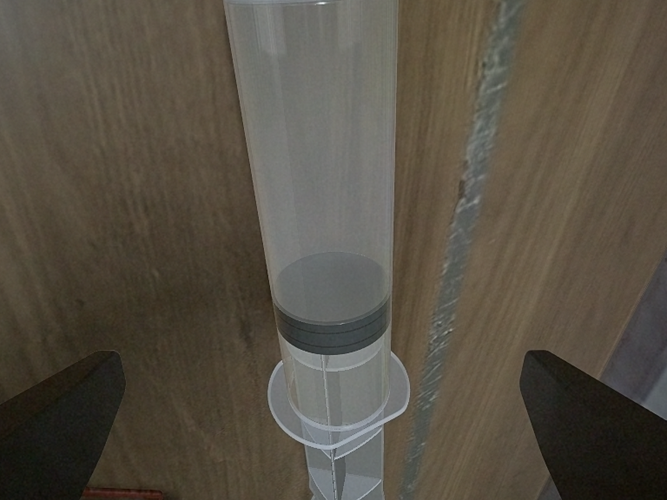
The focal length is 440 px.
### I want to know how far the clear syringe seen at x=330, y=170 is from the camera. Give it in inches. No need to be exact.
5

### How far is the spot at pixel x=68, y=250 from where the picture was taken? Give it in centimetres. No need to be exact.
15

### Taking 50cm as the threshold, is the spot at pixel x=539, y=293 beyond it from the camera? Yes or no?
No

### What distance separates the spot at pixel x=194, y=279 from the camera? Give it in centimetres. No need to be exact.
17

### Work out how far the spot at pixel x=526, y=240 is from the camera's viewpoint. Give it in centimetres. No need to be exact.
27

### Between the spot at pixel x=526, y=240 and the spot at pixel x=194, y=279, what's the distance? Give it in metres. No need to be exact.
0.20

